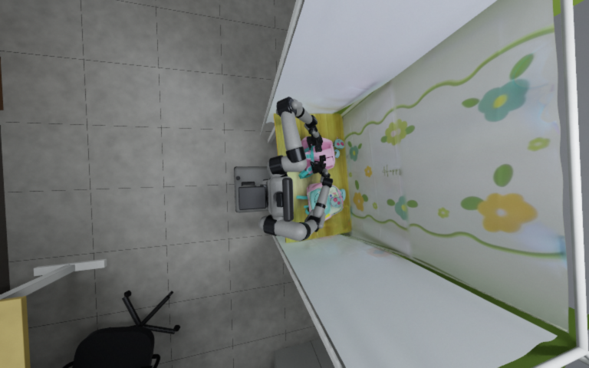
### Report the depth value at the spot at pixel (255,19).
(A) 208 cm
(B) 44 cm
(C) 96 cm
A

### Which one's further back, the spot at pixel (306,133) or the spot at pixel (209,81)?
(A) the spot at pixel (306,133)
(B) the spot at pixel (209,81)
B

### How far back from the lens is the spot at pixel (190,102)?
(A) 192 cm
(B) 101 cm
A

